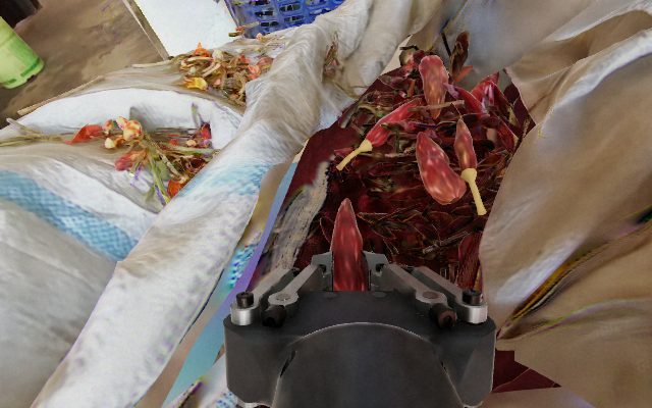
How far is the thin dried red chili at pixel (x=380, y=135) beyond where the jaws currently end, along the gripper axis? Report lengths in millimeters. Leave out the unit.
69
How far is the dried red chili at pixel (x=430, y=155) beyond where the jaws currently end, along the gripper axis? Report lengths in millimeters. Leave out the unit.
37
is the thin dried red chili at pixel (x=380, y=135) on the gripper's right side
yep
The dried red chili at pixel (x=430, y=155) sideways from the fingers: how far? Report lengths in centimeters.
6.3 right
